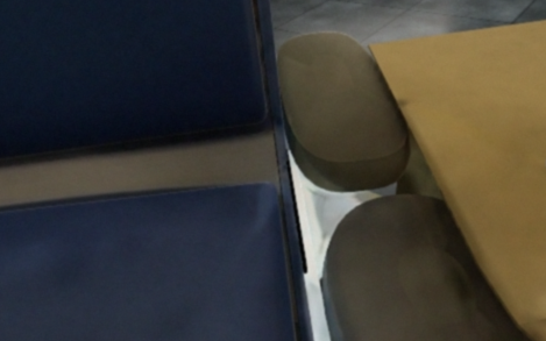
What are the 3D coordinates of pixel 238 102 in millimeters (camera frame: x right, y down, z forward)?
(-40, -78, 450)

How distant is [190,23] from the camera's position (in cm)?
39.9

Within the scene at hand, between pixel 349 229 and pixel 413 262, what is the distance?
0.085 m

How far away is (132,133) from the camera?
18.70 inches

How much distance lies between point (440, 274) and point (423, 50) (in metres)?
0.414

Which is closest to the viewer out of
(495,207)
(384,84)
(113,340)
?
(113,340)

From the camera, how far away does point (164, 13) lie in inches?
15.44

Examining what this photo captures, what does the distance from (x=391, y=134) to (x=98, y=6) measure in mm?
381

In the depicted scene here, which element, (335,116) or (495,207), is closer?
(495,207)

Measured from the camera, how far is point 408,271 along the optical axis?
0.425 m

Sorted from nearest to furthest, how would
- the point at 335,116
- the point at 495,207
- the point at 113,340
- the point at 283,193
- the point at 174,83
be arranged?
the point at 113,340
the point at 495,207
the point at 174,83
the point at 283,193
the point at 335,116

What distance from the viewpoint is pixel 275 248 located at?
400 millimetres

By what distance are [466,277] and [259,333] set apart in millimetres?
232

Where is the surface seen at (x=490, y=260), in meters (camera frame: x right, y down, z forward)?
(0.191, 0.079, 0.343)

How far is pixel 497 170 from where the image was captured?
42.9cm

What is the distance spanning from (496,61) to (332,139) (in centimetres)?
30.9

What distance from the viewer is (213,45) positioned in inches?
16.19

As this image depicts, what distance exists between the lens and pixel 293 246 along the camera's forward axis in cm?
44.3

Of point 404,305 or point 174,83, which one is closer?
point 404,305

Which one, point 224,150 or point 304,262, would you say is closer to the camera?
point 304,262

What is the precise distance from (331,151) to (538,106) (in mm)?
273

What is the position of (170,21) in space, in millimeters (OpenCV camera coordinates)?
(-104, -150, 396)

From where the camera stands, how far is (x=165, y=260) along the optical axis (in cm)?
40.3
